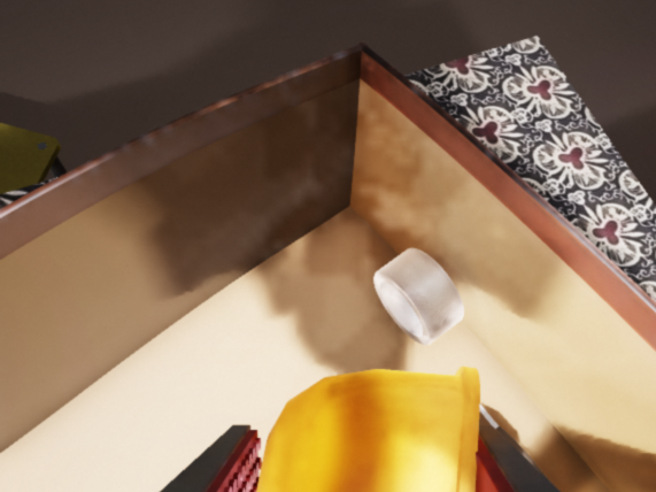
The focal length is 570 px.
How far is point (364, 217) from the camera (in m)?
0.284
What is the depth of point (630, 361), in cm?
18.5
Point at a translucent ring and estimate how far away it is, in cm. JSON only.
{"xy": [426, 315], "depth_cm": 23.3}
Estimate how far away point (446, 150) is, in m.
0.189
